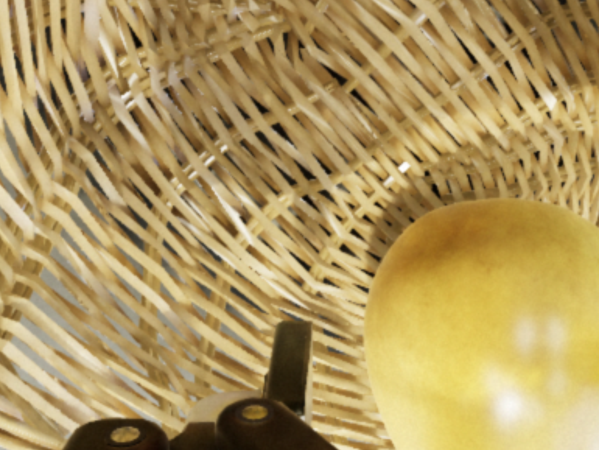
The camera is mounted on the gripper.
the yellow pear at 507,421 depth from viewpoint (inches): 6.0
the spot at 470,41 distance from viewpoint (inches): 6.5
estimated 3D distance, the yellow pear at 507,421 to the spot at 495,263 (inches): 1.2
Euclidean the spot at 203,390–the spot at 162,75 (inches): 2.8
the spot at 316,262 or the spot at 164,123 in front: spot at 164,123
camera range to the spot at 162,75 (inches): 6.2
